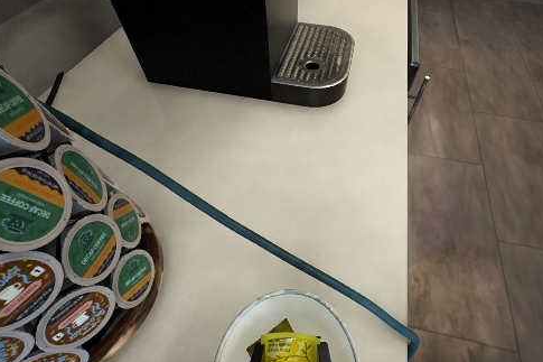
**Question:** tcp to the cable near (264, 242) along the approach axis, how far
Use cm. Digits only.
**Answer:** 7.2

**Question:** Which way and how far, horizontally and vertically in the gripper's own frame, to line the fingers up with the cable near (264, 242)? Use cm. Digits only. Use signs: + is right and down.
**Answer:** (-2.5, -6.0)

